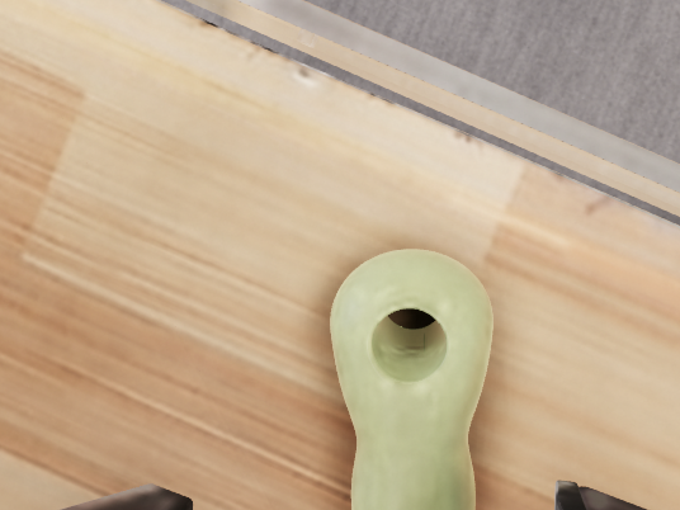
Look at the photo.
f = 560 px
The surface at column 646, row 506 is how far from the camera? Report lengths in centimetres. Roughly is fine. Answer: 9 centimetres
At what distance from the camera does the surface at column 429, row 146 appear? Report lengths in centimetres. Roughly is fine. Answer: 9 centimetres
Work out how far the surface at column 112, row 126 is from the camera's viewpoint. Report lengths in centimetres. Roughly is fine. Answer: 10 centimetres
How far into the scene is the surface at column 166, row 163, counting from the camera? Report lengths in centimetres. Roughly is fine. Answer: 9 centimetres
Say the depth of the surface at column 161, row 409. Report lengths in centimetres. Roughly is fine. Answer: 10 centimetres
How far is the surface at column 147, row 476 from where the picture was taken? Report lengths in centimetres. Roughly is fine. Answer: 10 centimetres
